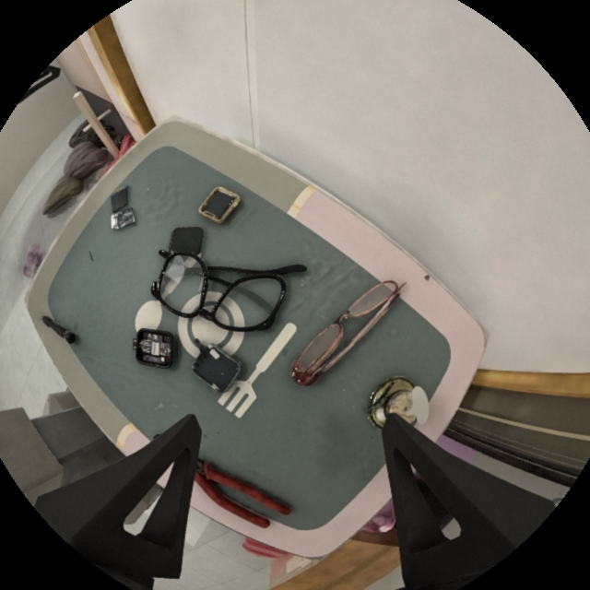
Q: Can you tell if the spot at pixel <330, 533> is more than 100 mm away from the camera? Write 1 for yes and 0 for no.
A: 1
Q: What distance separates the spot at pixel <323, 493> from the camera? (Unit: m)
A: Close to 0.198 m.
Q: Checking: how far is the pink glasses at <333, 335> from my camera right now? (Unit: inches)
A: About 8.5 in.
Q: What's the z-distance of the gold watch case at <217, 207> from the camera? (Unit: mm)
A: 242 mm.
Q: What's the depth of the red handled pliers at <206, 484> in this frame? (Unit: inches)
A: It's roughly 7.1 in from the lens.
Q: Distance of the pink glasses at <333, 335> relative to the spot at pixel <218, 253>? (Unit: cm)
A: Close to 14.7 cm.
